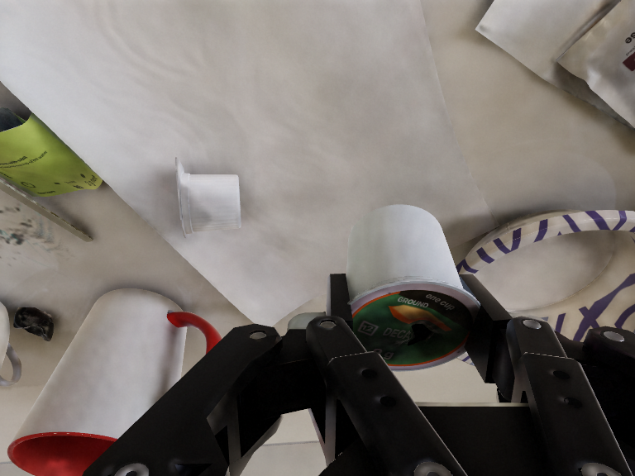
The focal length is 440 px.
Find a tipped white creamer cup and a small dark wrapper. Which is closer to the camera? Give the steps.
Tipped white creamer cup: pixel (220, 202), depth ≈ 22.1 cm
Small dark wrapper: pixel (22, 317), depth ≈ 32.7 cm
Compare the depths: 22.1 < 32.7
Answer: tipped white creamer cup
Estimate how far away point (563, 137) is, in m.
0.23
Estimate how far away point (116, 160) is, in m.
0.22
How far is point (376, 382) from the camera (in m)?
0.09
